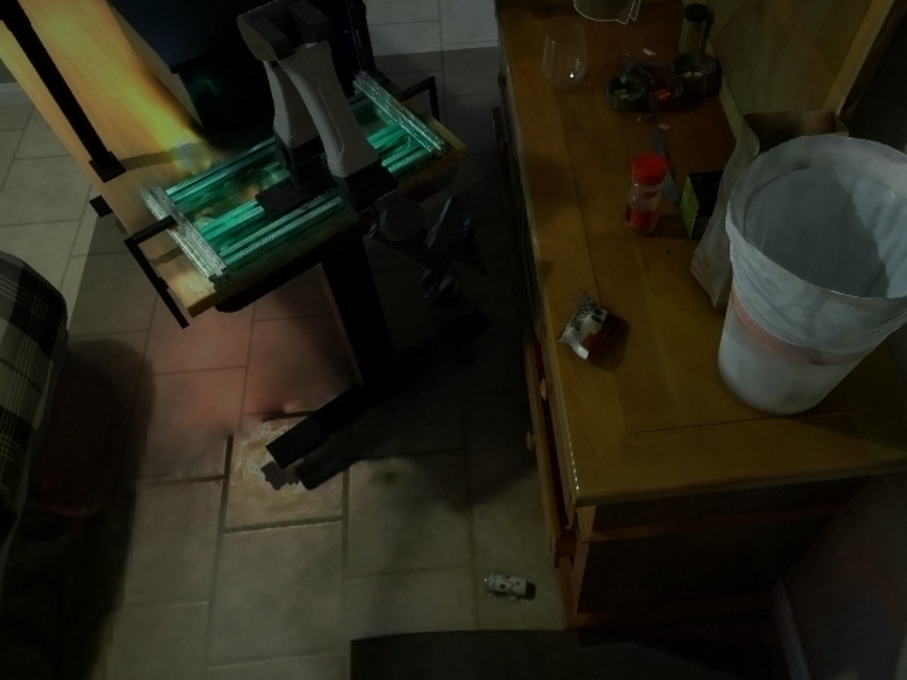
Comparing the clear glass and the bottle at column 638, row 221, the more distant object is the clear glass.
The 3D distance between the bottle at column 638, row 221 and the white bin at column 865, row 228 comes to 0.4 m.
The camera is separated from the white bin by 1.0 m.
